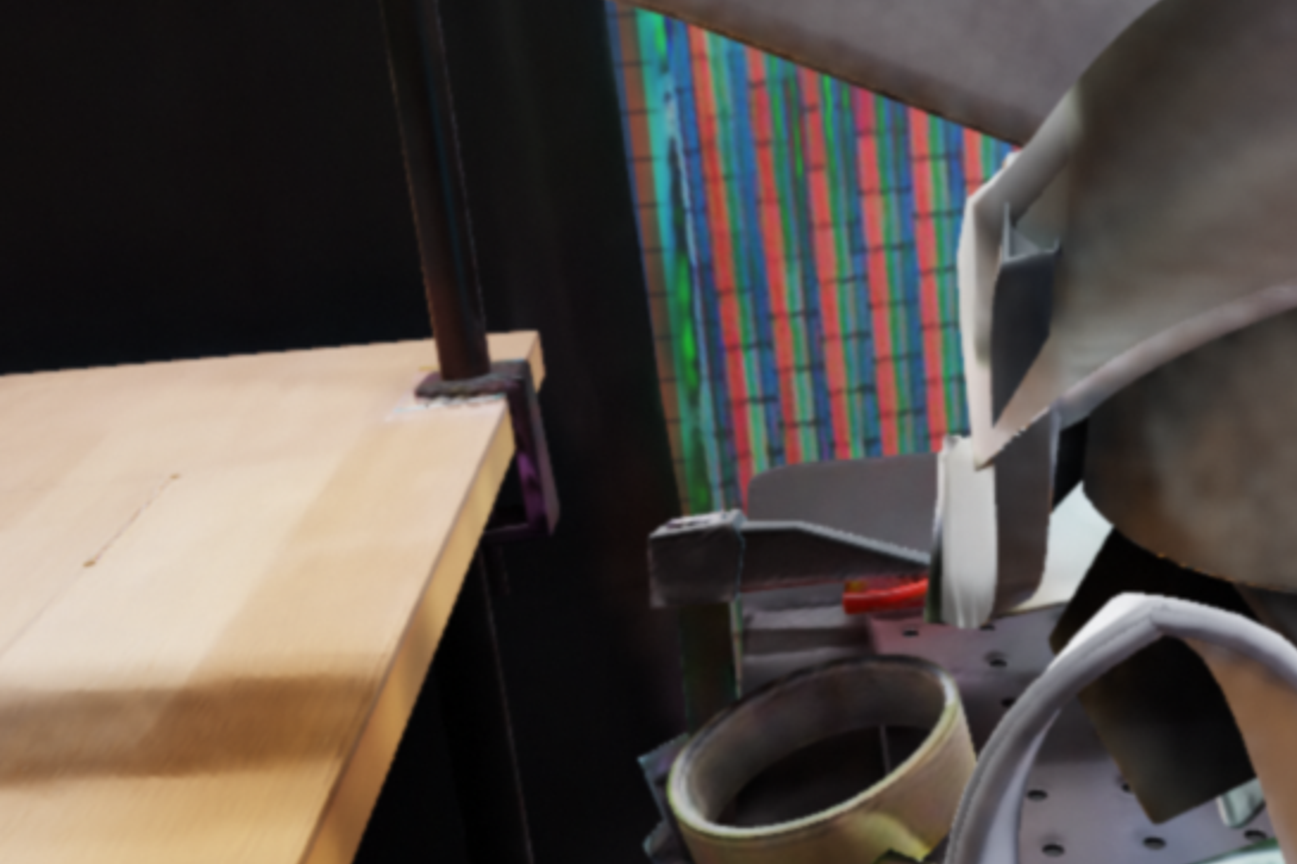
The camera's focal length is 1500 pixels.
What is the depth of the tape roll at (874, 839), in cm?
39.3
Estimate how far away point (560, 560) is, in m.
1.085
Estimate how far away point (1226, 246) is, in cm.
15.5
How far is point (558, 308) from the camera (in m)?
0.989
